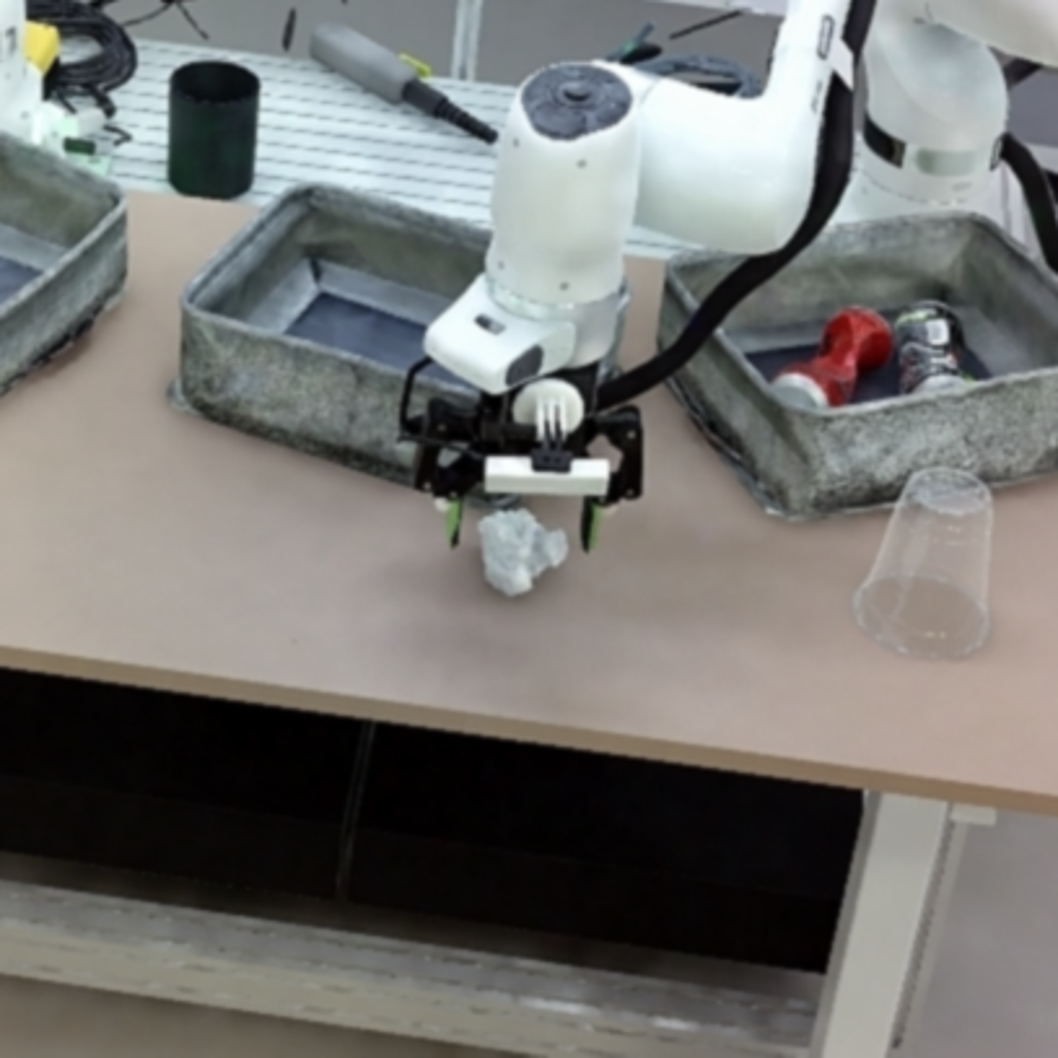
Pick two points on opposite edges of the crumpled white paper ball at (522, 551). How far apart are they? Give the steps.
True size ≈ 5.8 cm
Edge pixels: (482, 556), (567, 546)
Apparent size = √((567 − 482)² + (556 − 546)²) = 86 px
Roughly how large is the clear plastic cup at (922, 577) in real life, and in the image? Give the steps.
True size ≈ 12.5 cm
Edge pixels: (920, 655), (925, 469)
Apparent size = √((925 − 920)² + (655 − 469)²) = 186 px
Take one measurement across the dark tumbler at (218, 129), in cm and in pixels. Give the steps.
True size ≈ 7.7 cm
Edge pixels: (168, 128), (256, 131)
Apparent size = √((256 − 168)² + (131 − 128)²) = 88 px
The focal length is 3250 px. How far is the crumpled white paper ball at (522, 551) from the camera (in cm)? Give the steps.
Distance from the camera = focal length × true size ÷ apparent size = 3250 × 5.8 ÷ 86 = 219.2 cm
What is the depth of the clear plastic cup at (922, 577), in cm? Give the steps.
Distance from the camera = focal length × true size ÷ apparent size = 3250 × 12.5 ÷ 186 = 218.4 cm
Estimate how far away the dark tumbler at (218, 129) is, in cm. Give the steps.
Distance from the camera = focal length × true size ÷ apparent size = 3250 × 7.7 ÷ 88 = 284.4 cm
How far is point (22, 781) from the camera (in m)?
2.97
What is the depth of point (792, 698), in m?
2.13
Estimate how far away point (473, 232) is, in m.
2.44
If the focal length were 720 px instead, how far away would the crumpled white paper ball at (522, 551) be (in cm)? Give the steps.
Distance from the camera = focal length × true size ÷ apparent size = 720 × 5.8 ÷ 86 = 48.6 cm
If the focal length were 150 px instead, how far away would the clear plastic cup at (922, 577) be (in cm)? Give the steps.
Distance from the camera = focal length × true size ÷ apparent size = 150 × 12.5 ÷ 186 = 10.1 cm
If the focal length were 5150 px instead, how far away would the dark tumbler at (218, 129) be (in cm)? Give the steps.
Distance from the camera = focal length × true size ÷ apparent size = 5150 × 7.7 ÷ 88 = 450.6 cm
